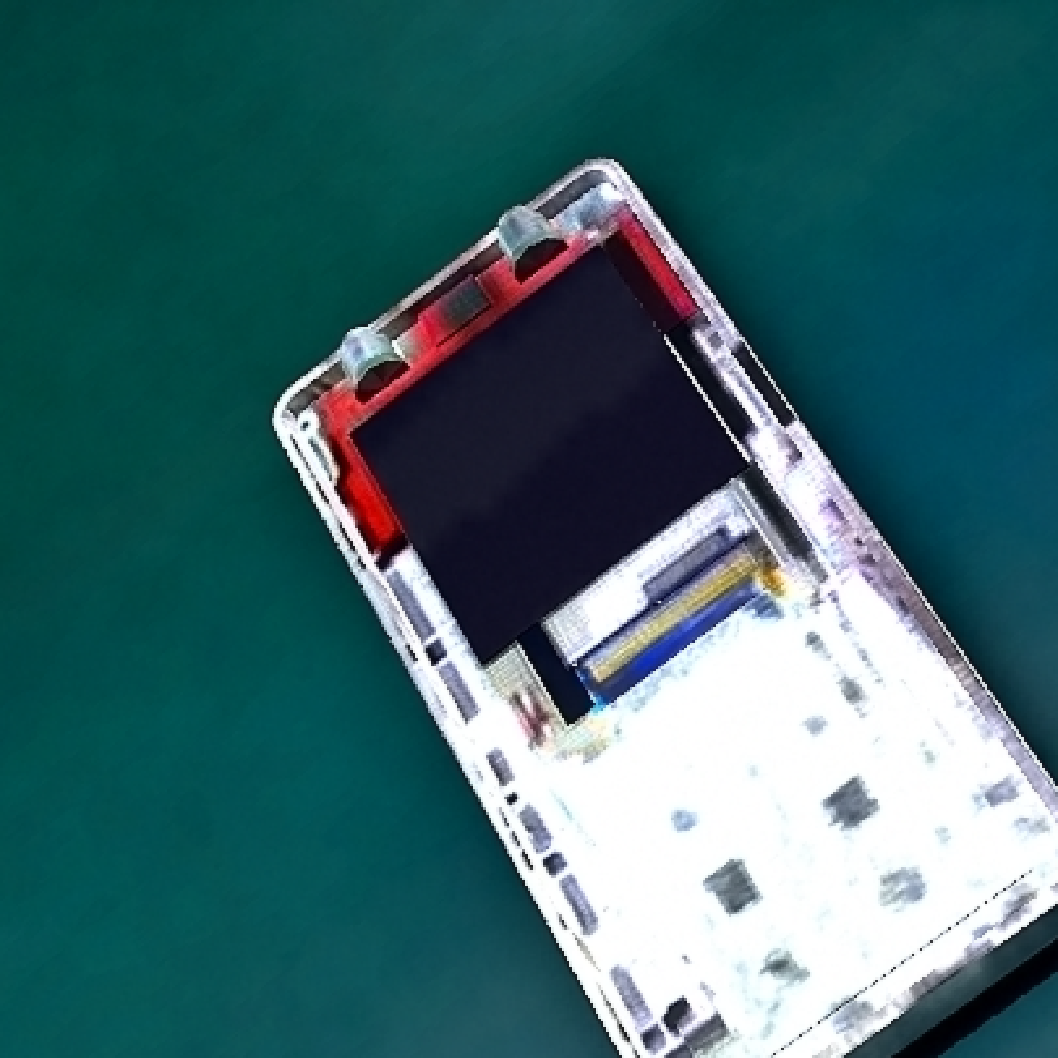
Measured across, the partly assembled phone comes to 0.058 m.
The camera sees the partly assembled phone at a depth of 0.410 m.
